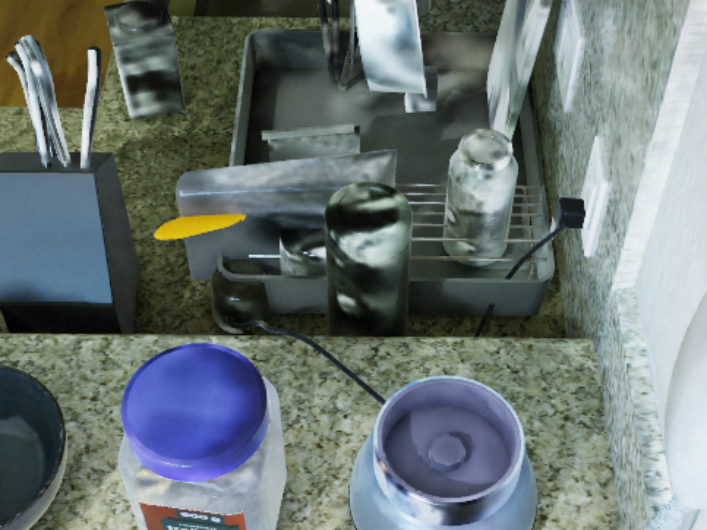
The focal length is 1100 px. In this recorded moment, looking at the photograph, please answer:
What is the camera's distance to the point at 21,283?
115.1 centimetres

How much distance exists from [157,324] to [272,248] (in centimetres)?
16.2

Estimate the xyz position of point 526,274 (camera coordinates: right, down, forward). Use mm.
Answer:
(202, 11, 1292)

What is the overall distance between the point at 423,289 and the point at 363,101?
36.2 cm

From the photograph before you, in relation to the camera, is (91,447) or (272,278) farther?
(272,278)

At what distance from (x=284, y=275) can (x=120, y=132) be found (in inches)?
15.42

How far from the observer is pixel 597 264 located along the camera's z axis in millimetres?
1082

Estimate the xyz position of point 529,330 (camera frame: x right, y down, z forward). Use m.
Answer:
(0.200, 0.074, 1.256)

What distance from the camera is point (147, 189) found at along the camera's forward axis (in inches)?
55.18

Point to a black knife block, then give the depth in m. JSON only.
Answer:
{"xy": [37, 252], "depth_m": 1.140}

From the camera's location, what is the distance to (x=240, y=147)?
4.551 ft

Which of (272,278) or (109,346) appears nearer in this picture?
(109,346)

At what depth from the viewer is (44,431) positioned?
3.321ft

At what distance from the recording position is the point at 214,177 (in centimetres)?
118.0

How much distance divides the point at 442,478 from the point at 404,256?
0.812 ft

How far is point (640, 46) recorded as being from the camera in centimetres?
91.9

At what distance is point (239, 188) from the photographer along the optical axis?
3.852 feet
